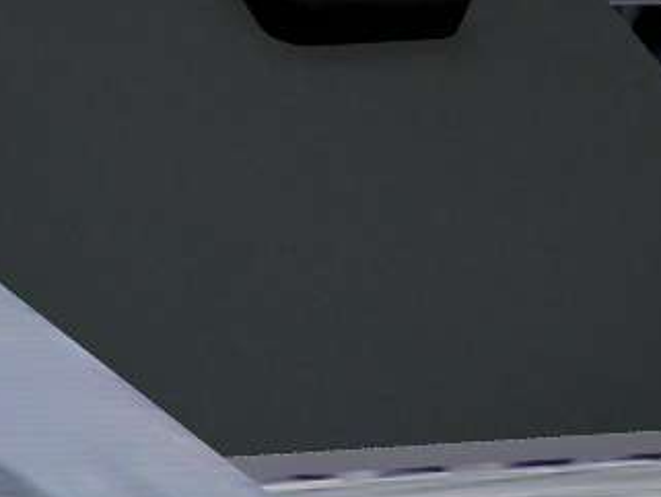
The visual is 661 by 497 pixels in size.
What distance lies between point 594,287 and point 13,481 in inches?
5.06

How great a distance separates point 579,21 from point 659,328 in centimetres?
5.2

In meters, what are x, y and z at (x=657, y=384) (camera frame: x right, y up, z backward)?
(0.027, -0.011, -0.286)

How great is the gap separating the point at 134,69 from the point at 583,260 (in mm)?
43

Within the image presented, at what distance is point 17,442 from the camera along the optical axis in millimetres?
180

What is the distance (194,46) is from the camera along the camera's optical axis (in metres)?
0.313

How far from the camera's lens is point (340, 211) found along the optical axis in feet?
0.972

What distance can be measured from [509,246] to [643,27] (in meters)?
0.156

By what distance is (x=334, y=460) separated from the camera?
0.223m

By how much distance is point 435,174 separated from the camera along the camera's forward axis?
0.305 meters

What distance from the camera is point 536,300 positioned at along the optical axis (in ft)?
0.959

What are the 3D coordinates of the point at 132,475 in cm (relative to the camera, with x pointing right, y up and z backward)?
(-1.0, -1.1, -17.6)

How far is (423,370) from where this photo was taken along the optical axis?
0.279 meters

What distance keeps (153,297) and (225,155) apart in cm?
2.5

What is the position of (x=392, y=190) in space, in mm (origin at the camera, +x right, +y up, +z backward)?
(5, 5, -301)

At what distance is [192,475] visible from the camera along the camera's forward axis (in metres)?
0.177

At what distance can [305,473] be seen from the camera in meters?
0.222

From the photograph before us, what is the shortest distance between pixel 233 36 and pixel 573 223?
37mm
